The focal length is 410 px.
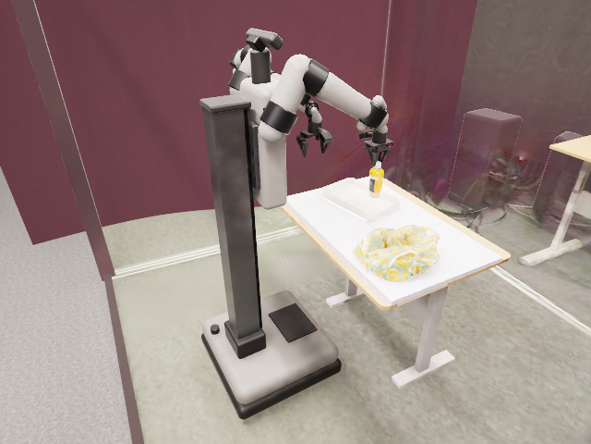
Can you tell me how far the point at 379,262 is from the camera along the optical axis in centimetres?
138.2

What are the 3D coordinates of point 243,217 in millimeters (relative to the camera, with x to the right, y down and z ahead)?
(-179, -14, 1398)

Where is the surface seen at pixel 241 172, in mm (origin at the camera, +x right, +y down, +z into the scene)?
(-175, -160, 1315)

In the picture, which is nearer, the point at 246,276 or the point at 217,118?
the point at 217,118

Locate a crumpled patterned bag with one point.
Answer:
(417,250)

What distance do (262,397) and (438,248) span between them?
90.1 cm

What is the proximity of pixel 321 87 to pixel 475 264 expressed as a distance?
0.828 metres

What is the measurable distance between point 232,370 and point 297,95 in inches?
43.41

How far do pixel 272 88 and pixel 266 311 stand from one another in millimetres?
1087

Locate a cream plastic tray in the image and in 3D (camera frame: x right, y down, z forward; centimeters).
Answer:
[351,198], at (25.5, -10.7, 185.5)

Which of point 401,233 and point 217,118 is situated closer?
point 217,118

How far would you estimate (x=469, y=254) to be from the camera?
1.489 metres

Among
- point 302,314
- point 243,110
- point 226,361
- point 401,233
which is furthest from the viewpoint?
point 302,314

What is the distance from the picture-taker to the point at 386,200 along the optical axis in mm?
1839

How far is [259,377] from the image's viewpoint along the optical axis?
1.599 metres

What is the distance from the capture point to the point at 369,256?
1434 mm

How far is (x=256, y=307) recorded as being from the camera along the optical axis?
1.625 meters

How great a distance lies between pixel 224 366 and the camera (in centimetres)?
166.5

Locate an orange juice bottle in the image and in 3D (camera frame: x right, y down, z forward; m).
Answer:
[376,189], at (0.337, -0.137, 1.698)

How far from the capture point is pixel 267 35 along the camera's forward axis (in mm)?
1150
